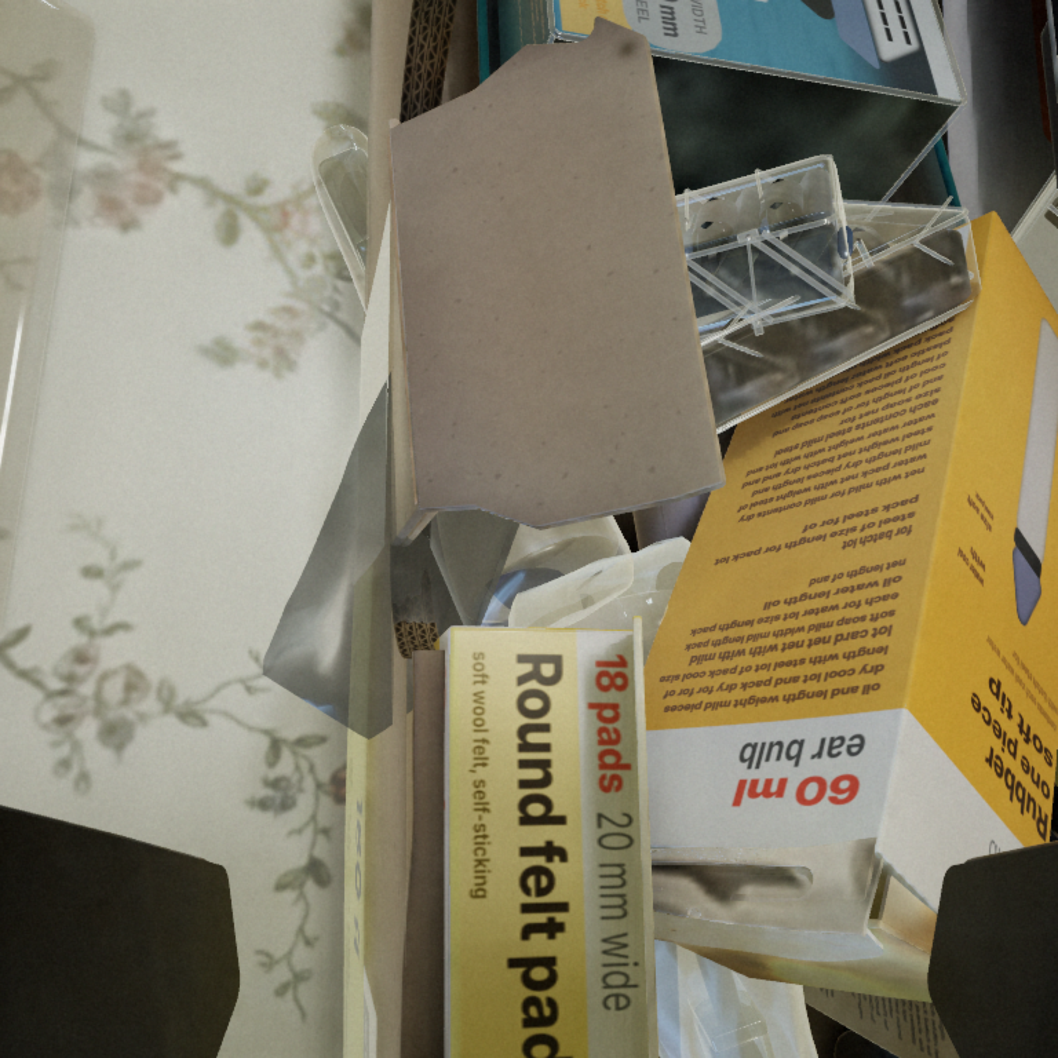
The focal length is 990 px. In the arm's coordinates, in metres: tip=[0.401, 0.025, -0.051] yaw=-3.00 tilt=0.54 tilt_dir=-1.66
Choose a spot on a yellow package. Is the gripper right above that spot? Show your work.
Yellow package: at (520, 956)
Going straight down, the gripper lands at: (520, 855)
Error right in the picture: about 0.000 m
Error up in the picture: about -0.010 m
Picture right, in the arm's axes = (cos(yaw), sin(yaw)) = (cos(-3.00), sin(-3.00)) = (-0.990, -0.141)
Picture up, in the arm's axes = (-sin(yaw), cos(yaw)) = (0.141, -0.990)
Move = error right * picture right + error up * picture up = 0.000 * (-0.990, -0.141) + (-0.010) * (0.141, -0.990) = (-0.001, 0.010) m
Target = tip + move = (0.401, 0.025) + (-0.001, 0.010) = (0.400, 0.035) m
Distance to move = sqrt((-0.001)^2 + 0.010^2) = 0.010 m
Lined up (within 0.02 m)? 0.010 < 0.02, so yes
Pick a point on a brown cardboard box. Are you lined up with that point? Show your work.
Brown cardboard box: at (496, 285)
Going straight down, the gripper lands at: (520, 855)
Error right in the picture: about -0.003 m
Error up in the picture: about 0.068 m
Picture right, in the arm's axes = (cos(yaw), sin(yaw)) = (cos(-3.00), sin(-3.00)) = (-0.990, -0.141)
Picture up, in the arm's axes = (-sin(yaw), cos(yaw)) = (0.141, -0.990)
Move = error right * picture right + error up * picture up = -0.003 * (-0.990, -0.141) + 0.068 * (0.141, -0.990) = (0.013, -0.067) m
Target = tip + move = (0.401, 0.025) + (0.013, -0.067) = (0.414, -0.042) m
Distance to move = sqrt(0.013^2 + (-0.067)^2) = 0.068 m
Lined up (within 0.02 m)? 0.068 >= 0.02, so no
